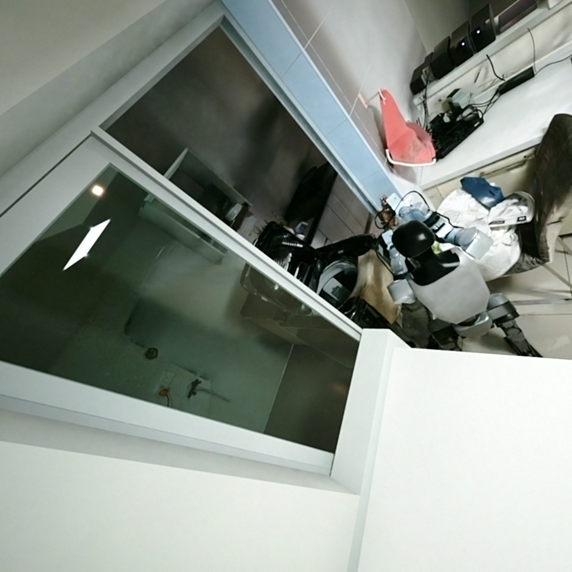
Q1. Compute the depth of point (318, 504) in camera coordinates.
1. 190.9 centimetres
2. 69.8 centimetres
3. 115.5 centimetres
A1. 2. 69.8 centimetres

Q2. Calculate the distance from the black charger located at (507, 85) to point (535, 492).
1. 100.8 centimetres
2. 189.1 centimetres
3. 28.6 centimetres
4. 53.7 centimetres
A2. 2. 189.1 centimetres

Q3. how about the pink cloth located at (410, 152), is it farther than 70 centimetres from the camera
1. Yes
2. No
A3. 1. Yes

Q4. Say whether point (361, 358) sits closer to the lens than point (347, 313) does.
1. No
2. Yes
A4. 2. Yes

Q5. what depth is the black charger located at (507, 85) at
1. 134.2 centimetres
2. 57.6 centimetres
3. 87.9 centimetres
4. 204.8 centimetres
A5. 1. 134.2 centimetres

